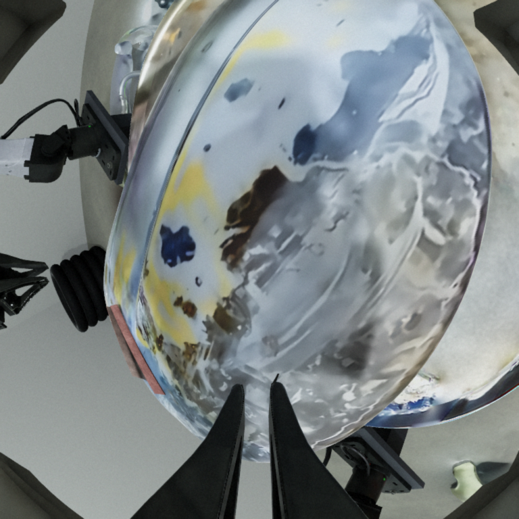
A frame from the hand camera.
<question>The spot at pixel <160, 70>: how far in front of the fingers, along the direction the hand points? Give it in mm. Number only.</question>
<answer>325</answer>
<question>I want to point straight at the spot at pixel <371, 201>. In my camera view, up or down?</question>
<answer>up</answer>
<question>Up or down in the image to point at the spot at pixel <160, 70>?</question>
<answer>up</answer>
